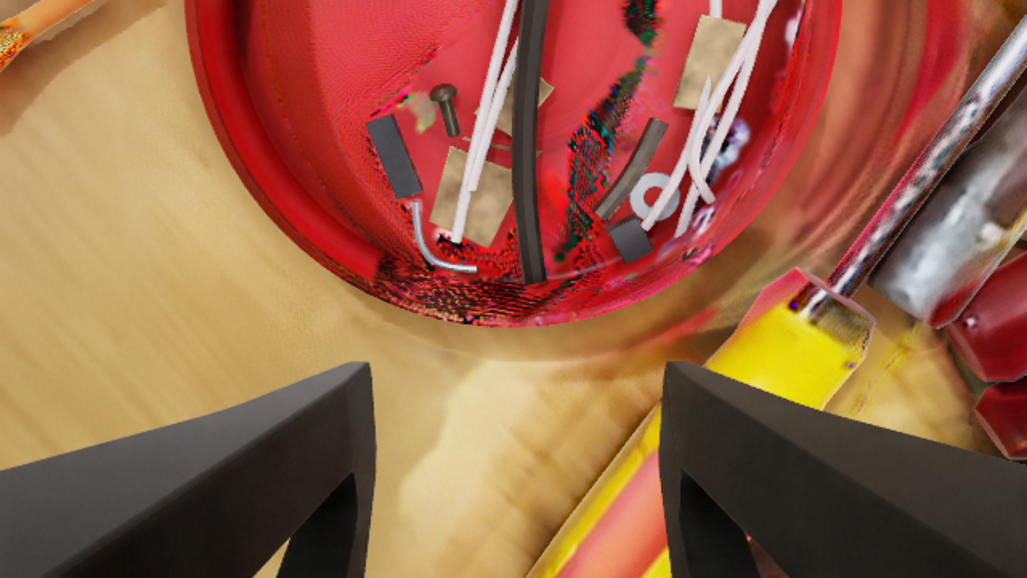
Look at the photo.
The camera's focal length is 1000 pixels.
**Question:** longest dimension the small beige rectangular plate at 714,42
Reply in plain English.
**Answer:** The actual length of the small beige rectangular plate at 714,42 is close to 0.7 inches.

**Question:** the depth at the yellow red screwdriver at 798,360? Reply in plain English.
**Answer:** From the lens, the yellow red screwdriver at 798,360 is about 7.3 inches away.

